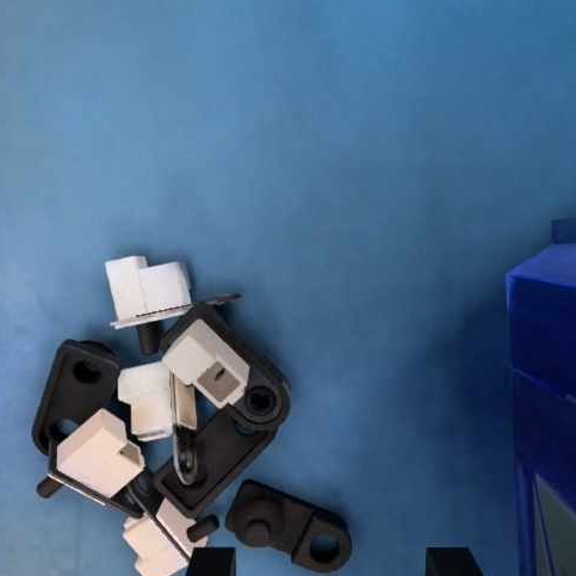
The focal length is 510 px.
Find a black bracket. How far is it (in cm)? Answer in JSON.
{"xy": [264, 503], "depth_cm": 17.9}
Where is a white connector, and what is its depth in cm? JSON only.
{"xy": [200, 350], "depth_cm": 14.1}
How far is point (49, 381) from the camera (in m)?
0.164
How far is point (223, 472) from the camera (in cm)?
17.6
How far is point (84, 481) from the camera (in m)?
0.164
